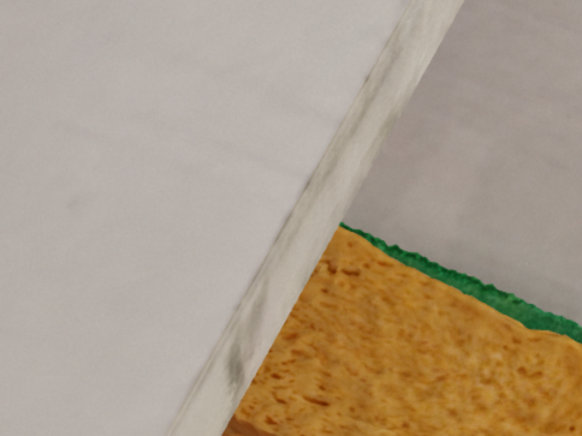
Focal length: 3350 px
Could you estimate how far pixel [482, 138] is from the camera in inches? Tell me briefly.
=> I'd say 32.1 inches.
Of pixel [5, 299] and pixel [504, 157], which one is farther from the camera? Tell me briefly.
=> That would be pixel [504, 157].
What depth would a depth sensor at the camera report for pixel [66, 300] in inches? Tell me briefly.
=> Approximately 19.6 inches.
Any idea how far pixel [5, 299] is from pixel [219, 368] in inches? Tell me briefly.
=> About 1.4 inches.
